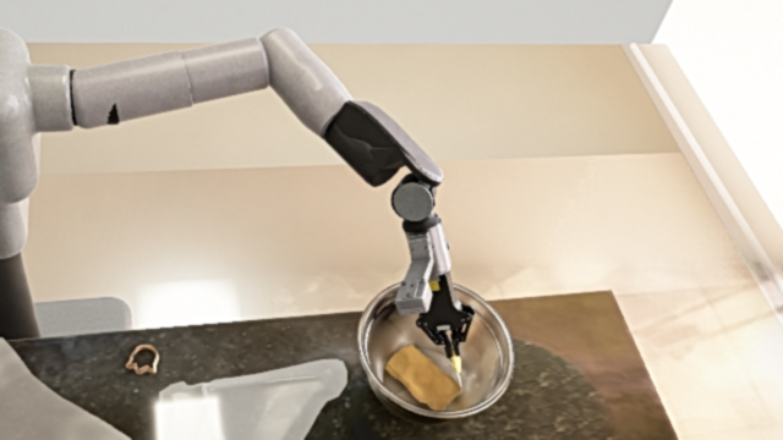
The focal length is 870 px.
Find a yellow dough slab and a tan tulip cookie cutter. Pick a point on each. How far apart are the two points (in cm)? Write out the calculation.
Yellow dough slab: pixel (403, 366), depth ~ 147.3 cm
Tan tulip cookie cutter: pixel (153, 372), depth ~ 140.3 cm
Difference in the image plane ~ 40.5 cm
Depth difference = 147.3 - 140.3 = 7.0 cm
Total distance = sqrt(difference in the image plane**2 + depth difference**2) = sqrt(40.5**2 + 7.0**2) = 41.1 cm
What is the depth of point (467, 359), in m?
1.503
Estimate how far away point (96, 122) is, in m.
1.296
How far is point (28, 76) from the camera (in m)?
1.250
